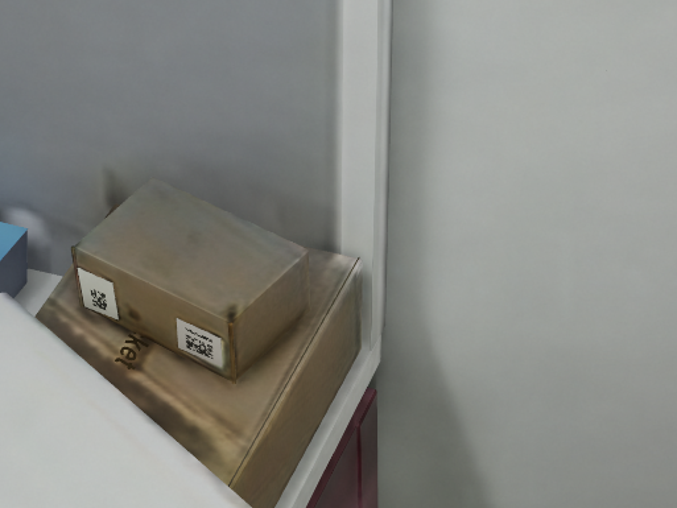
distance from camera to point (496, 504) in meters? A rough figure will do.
1.9
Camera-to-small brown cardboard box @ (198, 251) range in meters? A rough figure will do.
1.7
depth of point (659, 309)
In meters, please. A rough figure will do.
1.8
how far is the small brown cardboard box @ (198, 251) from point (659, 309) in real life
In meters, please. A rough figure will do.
0.3
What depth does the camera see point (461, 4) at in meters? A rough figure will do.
1.7
